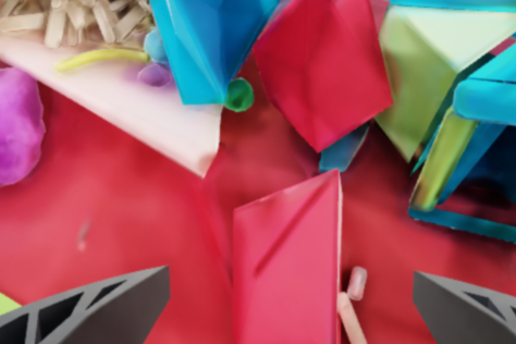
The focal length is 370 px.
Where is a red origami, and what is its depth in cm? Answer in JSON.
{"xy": [346, 83], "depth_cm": 20.2}
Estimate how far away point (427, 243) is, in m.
0.210
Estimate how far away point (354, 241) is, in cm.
21.3
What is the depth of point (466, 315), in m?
0.086
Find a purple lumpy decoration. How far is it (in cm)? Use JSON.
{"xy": [9, 113], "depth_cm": 23.3}
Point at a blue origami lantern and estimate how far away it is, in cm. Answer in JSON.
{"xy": [501, 109], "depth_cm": 13.9}
